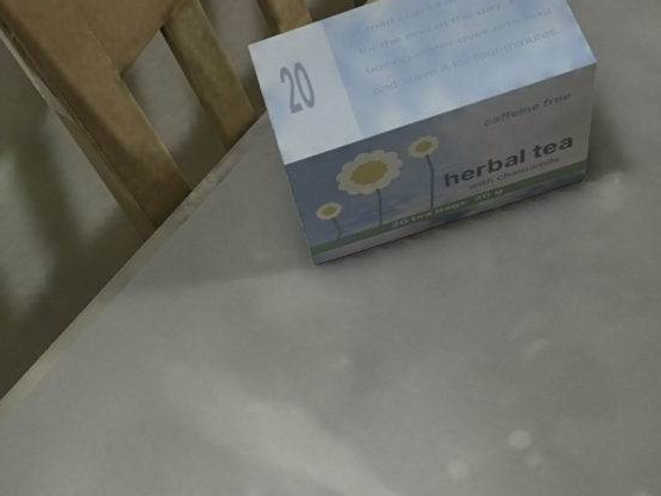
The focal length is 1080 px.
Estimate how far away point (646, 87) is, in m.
0.502
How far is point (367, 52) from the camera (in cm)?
44.7
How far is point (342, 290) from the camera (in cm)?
49.5
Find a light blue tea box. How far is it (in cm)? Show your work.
Location: (354, 129)
Edge pixels: (280, 153), (593, 54)
Size in pixels = √((593 - 280)² + (153 - 54)²) = 328 px
Actual size ≈ 12.8 cm
Distance from the camera = focal length × actual size / size in pixels = 1080 × 12.8 / 328 = 42.1 cm
